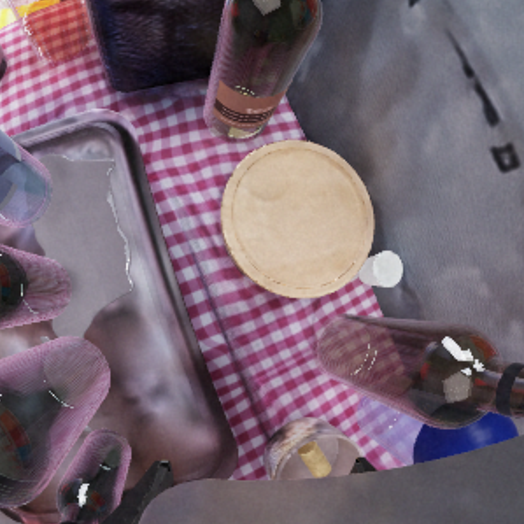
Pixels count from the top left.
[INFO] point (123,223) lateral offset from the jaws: left 5.1 inches
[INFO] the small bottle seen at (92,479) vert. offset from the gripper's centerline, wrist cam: down 4.7 inches
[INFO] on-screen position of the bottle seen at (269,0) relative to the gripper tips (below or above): above
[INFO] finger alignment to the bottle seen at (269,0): right 0.3 inches and up 7.5 inches
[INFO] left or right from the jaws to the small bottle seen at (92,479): left
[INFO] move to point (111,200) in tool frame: left 5.7 inches, up 1.4 inches and forward 10.2 inches
